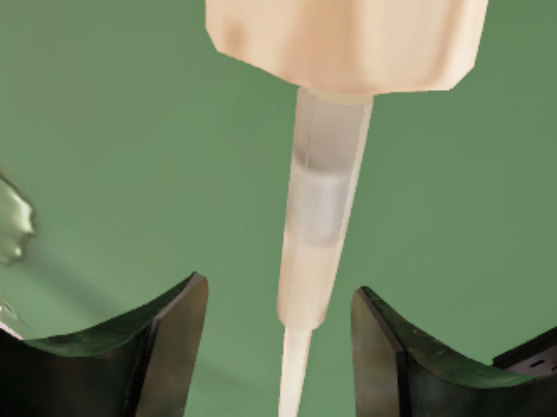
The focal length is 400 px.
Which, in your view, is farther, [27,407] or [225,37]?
[225,37]

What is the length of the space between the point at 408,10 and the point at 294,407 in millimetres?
335

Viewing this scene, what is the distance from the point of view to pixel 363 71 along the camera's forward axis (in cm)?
14.6

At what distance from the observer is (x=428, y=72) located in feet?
0.46

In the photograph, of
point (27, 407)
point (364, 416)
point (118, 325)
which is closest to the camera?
point (27, 407)

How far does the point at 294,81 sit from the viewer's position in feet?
0.52

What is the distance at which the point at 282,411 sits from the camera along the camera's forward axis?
350mm

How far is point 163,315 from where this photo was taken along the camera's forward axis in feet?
0.31

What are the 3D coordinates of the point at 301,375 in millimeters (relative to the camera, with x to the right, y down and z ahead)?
(19, 133, 301)

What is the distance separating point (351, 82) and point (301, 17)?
0.105ft

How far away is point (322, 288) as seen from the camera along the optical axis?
222 millimetres

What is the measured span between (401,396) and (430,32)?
120mm

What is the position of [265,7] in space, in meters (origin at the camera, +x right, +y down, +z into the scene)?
(-0.004, -0.077, 0.141)

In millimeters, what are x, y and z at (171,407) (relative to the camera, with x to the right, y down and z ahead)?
(-31, 58, 104)

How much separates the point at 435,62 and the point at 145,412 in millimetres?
146

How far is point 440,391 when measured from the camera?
0.06m

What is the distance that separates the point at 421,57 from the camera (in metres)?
0.14

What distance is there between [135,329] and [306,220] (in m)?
0.12

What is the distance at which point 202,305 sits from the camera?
14.0 centimetres

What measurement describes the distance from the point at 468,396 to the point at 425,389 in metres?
0.02

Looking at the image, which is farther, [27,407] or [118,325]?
[118,325]

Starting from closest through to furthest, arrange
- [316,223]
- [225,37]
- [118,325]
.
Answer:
[118,325]
[225,37]
[316,223]
